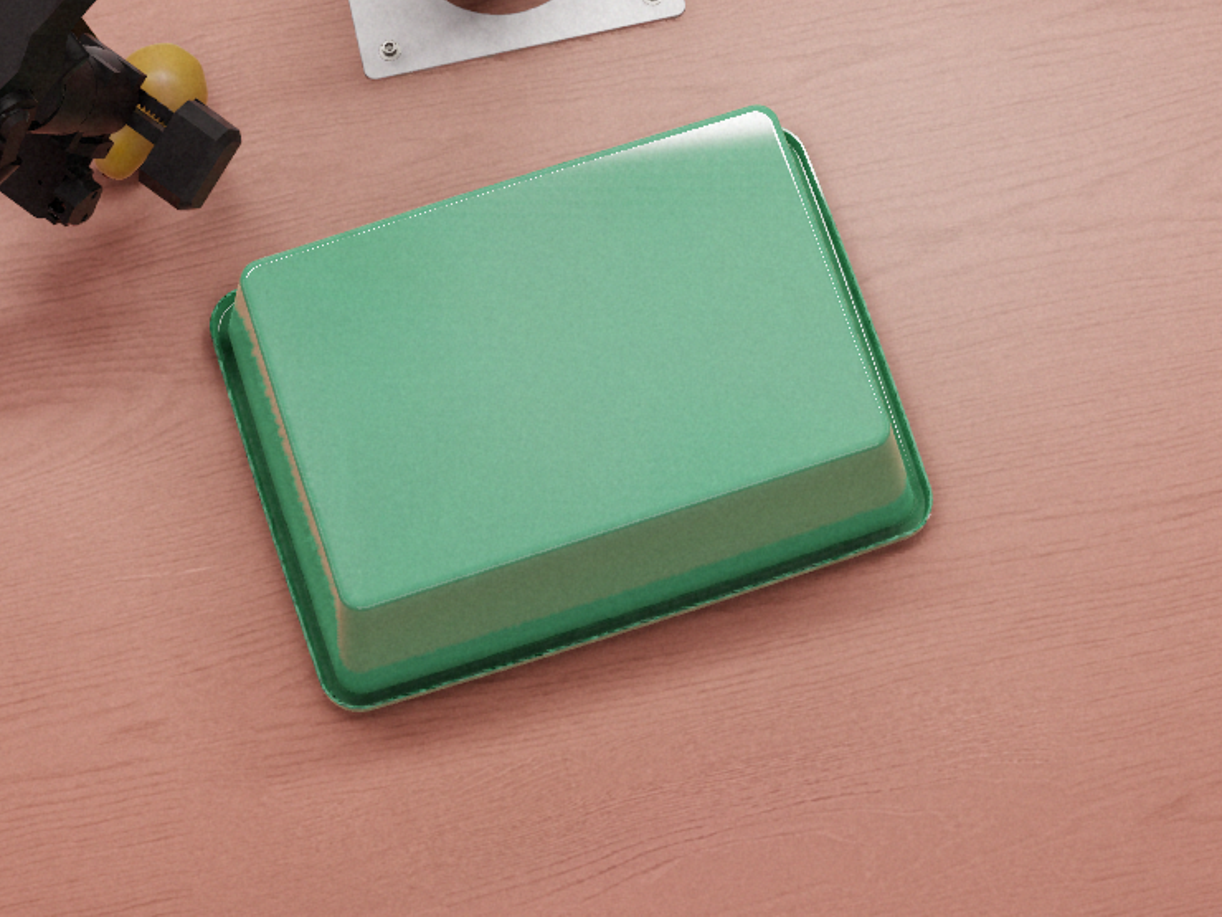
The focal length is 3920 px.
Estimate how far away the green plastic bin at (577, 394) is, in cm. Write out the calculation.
Real size: about 41.2 cm
Edges: (261, 503), (867, 308)
Size in the image = sqrt((867 - 261)^2 + (503 - 308)^2) = 637 px
Depth = focal length * real size / size in the image = 3920 * 41.2 / 637 = 253.5 cm
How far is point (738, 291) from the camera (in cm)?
243.0
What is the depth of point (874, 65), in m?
2.613
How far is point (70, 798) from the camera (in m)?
2.473
